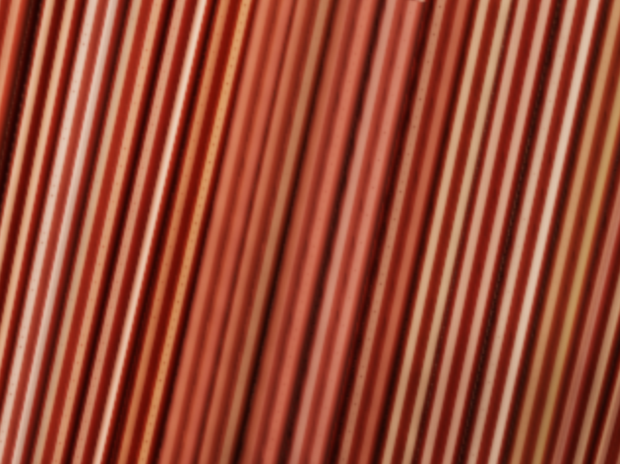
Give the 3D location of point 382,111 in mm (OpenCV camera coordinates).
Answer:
(10, -16, 162)

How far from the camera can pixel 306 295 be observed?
0.166 metres

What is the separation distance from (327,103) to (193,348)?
0.041 meters

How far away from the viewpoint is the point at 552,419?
6.40 inches

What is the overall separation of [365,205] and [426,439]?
0.109ft

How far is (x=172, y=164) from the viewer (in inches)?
6.72

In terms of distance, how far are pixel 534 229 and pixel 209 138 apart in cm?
4.6

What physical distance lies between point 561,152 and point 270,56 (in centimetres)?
4.1

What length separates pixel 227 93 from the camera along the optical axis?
16.7 centimetres

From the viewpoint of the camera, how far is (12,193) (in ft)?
0.581

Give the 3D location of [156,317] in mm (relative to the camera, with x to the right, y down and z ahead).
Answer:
(-21, 12, 175)

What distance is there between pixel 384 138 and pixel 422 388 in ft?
0.118

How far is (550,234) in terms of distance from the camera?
15.9 cm

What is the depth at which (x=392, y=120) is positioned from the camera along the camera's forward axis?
0.161m

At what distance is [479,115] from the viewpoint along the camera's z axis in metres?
0.161

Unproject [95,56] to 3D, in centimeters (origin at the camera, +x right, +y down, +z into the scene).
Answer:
(-2.9, -2.4, 17.1)

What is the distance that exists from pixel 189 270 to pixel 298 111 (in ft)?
0.093

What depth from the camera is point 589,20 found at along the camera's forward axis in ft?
0.500
